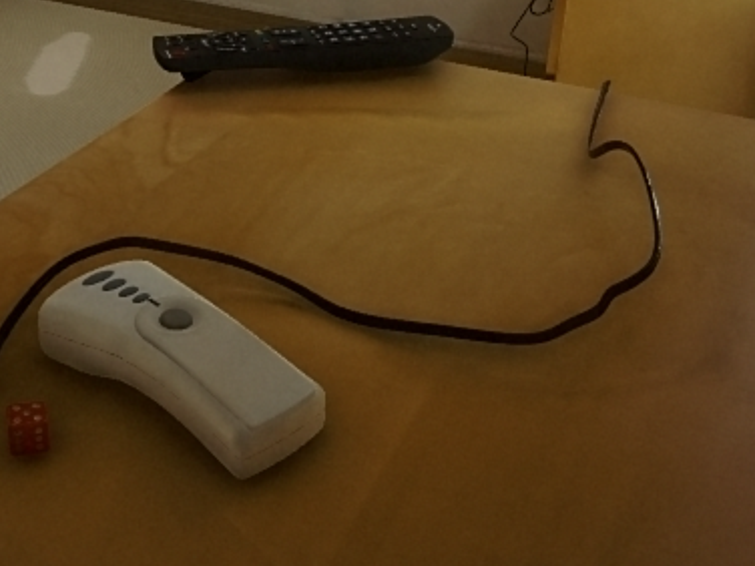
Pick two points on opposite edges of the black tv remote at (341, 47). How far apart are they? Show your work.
True size ≈ 21.0 cm
Opposite edges: (156, 61), (453, 39)
Size in pixels = √((453 - 156)² + (61 - 39)²) = 298 px
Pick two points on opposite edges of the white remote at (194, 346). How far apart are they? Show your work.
True size ≈ 4.6 cm
Opposite edges: (158, 403), (218, 309)
Size in pixels = √((218 - 158)² + (403 - 309)²) = 112 px
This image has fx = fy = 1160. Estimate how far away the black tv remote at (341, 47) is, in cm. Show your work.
Distance = focal length × true size / size in pixels = 1160 × 21.0 / 298 = 81.7 cm
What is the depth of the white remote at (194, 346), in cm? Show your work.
Distance = focal length × true size / size in pixels = 1160 × 4.6 / 112 = 47.6 cm
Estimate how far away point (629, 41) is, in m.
2.017
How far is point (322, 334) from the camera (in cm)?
53.1
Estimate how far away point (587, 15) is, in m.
2.031
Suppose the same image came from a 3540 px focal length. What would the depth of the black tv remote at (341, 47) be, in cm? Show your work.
Distance = focal length × true size / size in pixels = 3540 × 21.0 / 298 = 249.5 cm
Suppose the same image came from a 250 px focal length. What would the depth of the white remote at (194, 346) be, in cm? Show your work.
Distance = focal length × true size / size in pixels = 250 × 4.6 / 112 = 10.3 cm
